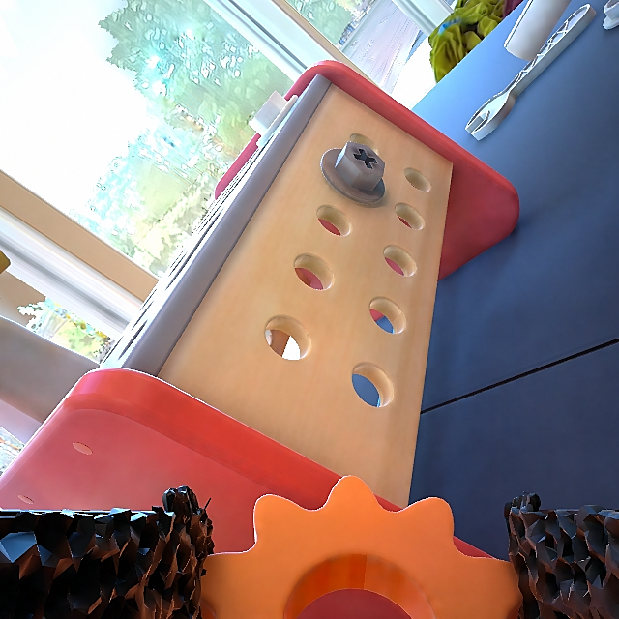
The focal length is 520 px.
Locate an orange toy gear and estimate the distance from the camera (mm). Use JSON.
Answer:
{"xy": [422, 555], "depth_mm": 82}

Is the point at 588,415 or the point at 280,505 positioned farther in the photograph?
the point at 588,415

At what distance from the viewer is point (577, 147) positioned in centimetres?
32.6

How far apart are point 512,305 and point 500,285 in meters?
0.023

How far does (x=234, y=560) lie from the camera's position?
81 mm

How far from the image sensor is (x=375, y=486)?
156 mm

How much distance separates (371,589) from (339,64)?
275 mm

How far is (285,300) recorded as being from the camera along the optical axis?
182 mm

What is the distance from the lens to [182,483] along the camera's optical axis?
0.479 ft

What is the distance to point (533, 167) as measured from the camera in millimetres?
357

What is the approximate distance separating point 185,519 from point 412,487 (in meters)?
0.209

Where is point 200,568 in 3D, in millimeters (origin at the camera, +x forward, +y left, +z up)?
(79, 17, -40)

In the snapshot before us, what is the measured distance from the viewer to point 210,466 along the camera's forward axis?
0.134 meters

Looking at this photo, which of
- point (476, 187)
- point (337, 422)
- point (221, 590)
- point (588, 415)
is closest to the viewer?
point (221, 590)

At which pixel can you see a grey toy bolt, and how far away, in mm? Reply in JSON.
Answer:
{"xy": [340, 168], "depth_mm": 234}

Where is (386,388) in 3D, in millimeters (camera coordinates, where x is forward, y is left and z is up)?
(185, -27, -28)

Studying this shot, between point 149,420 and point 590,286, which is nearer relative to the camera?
point 149,420

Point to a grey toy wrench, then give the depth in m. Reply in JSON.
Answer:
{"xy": [583, 14], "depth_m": 0.425}

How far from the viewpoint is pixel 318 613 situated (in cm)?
19.7

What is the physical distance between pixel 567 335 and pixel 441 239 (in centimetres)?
7.2
